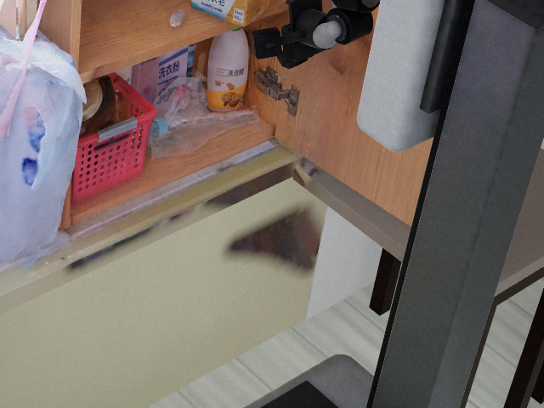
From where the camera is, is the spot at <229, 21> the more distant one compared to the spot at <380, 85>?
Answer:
Yep
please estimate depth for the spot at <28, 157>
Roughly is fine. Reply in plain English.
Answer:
Looks like 2.0 m.
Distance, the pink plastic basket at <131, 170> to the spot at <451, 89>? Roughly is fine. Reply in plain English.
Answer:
The distance is about 0.7 m.
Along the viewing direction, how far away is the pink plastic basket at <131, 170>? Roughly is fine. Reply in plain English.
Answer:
About 2.3 m from the camera.
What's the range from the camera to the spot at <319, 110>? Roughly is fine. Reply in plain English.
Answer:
The depth is 2.4 m.
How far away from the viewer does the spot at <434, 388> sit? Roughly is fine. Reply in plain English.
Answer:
That's 2.0 m.
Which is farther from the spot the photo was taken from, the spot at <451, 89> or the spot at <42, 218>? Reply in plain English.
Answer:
The spot at <42, 218>, it's more distant.
